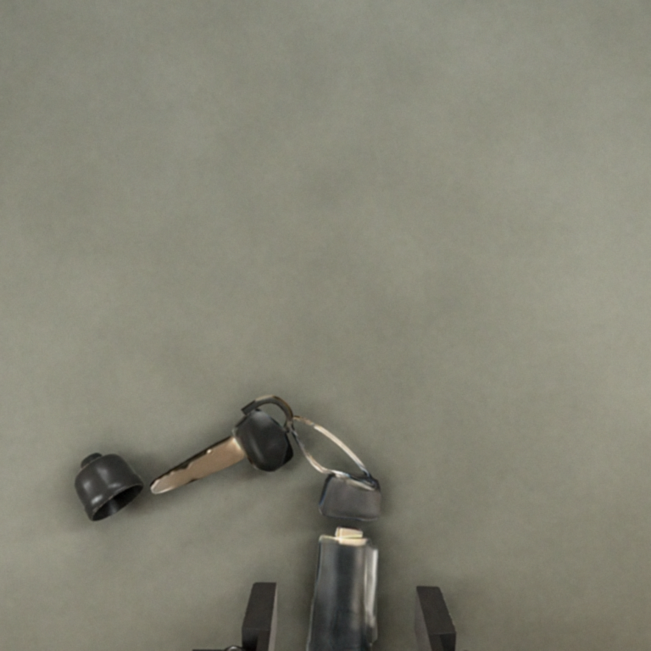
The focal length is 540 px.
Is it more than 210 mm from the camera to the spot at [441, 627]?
No.
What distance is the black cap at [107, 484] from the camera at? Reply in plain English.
Maybe 172 mm.
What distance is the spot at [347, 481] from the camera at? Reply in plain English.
Approximately 175 mm.
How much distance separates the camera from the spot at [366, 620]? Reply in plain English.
Approximately 165 mm.
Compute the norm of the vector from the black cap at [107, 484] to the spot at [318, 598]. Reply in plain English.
75 mm
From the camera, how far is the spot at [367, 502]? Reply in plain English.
I'd say 179 mm.
